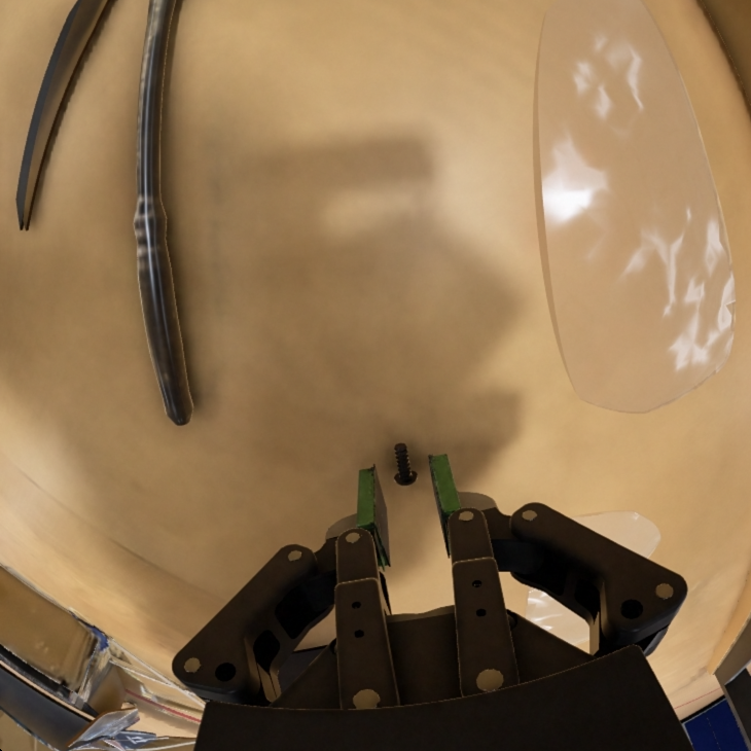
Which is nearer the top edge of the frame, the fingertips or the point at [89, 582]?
the fingertips
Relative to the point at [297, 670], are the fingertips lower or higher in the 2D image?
higher
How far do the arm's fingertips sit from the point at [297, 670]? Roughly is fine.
about 9 inches
